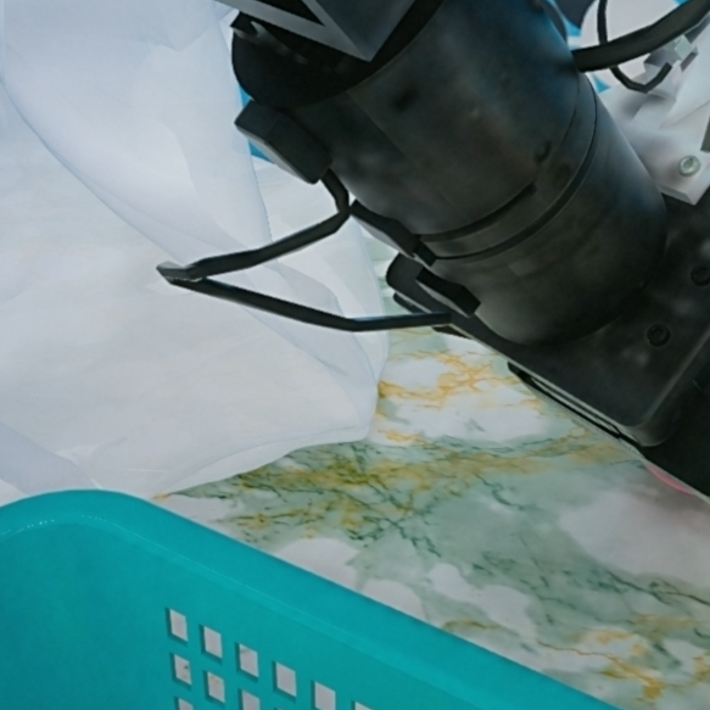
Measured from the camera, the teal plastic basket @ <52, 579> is 25.6cm away.
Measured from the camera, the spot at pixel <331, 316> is 24.9cm away.
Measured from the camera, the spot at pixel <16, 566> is 25.2cm away.
